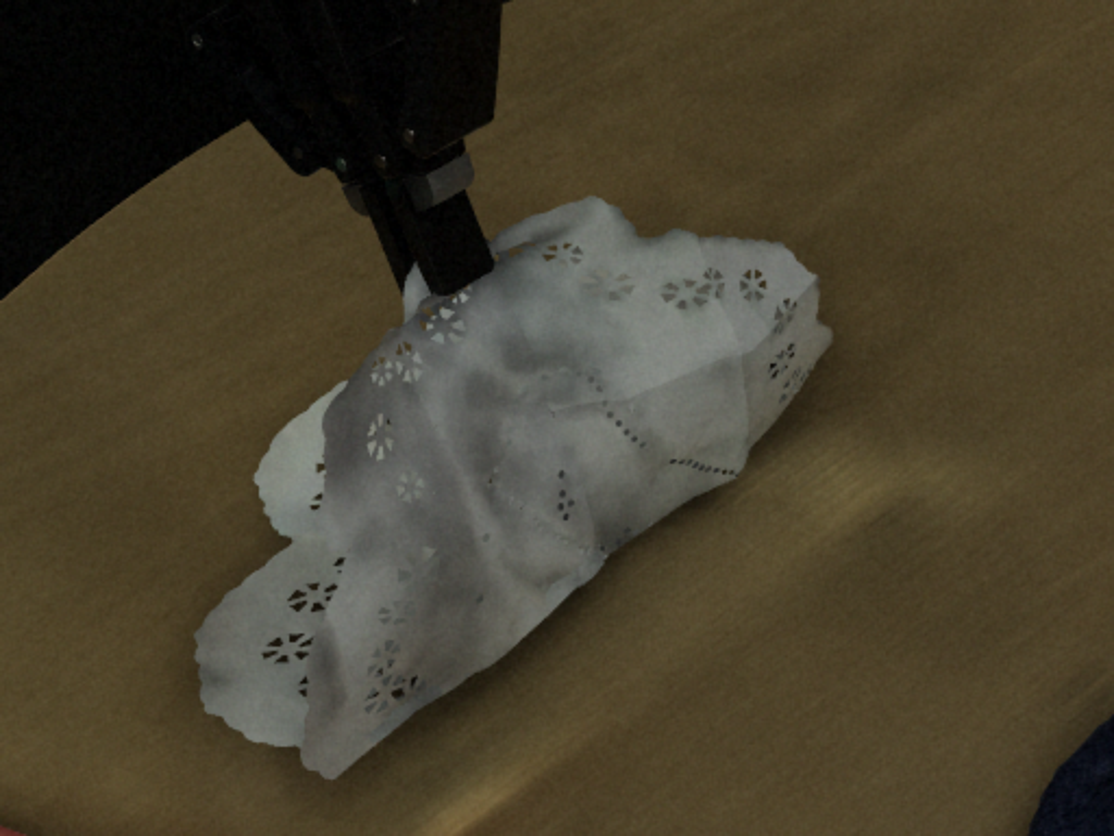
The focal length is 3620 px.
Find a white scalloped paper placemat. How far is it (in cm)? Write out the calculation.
Pixel: (625, 395)
Endpoints: (196, 661), (745, 239)
Size in the image = √((745 - 196)² + (661 - 239)²) = 692 px
Actual size ≈ 20.7 cm
Distance from the camera = focal length · actual size / size in the image = 3620 · 20.7 / 692 = 108.3 cm
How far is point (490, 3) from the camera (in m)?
0.999
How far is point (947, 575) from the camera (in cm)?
111.7
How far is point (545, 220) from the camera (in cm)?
106.4
